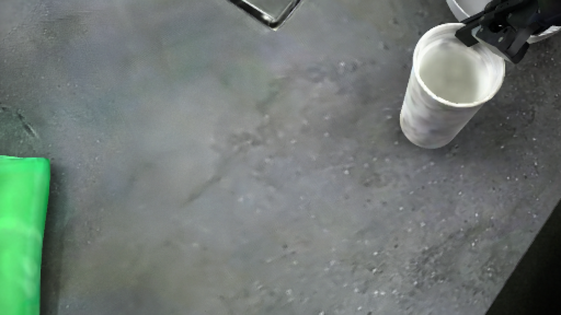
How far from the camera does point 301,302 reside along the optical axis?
3.482ft

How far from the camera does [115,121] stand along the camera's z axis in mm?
1122

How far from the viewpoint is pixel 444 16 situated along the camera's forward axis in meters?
1.182

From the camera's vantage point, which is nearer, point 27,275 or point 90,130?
point 27,275

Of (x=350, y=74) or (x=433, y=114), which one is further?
(x=350, y=74)

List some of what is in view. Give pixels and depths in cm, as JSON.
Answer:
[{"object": "cup", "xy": [442, 74], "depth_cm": 106.7}]

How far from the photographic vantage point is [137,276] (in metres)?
1.064

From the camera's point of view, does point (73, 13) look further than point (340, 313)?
Yes

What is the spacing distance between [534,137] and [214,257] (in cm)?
38.6

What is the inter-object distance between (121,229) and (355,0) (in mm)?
385

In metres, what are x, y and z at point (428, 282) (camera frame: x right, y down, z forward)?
(0.159, 0.134, 1.074)

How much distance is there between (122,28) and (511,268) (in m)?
0.516

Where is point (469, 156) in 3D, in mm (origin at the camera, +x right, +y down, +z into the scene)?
(212, -1, 1124)

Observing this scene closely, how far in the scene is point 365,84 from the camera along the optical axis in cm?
114.9

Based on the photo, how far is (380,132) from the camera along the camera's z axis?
3.706 ft

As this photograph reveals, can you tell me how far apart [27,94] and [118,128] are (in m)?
0.111

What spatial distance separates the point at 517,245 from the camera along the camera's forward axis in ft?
3.580

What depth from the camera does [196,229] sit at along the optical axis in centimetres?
108.4
